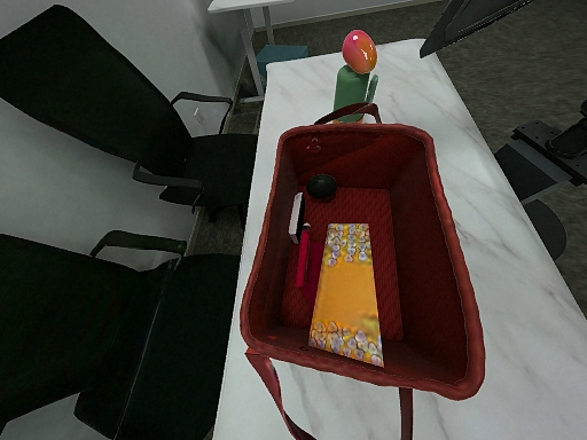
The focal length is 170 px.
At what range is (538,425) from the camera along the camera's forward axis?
0.252 metres

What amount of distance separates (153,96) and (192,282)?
0.856 m

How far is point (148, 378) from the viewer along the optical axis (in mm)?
584

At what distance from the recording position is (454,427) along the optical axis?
0.261 meters

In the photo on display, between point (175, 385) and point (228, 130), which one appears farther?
point (228, 130)

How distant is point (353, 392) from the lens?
0.292 meters

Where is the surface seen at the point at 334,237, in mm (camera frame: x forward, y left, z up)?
(270, -64, -28)

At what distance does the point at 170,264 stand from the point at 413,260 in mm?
889

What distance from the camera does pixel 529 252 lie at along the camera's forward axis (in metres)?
0.345

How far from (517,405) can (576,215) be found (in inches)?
61.20

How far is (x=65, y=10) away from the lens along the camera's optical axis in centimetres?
57.7

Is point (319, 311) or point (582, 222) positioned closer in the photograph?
point (319, 311)

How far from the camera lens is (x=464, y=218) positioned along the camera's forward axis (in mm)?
389

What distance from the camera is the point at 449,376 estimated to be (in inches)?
7.02

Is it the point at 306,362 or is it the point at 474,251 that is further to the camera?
the point at 474,251

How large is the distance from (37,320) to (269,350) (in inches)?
27.78

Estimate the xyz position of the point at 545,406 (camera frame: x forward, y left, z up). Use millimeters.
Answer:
(259, -378, -280)
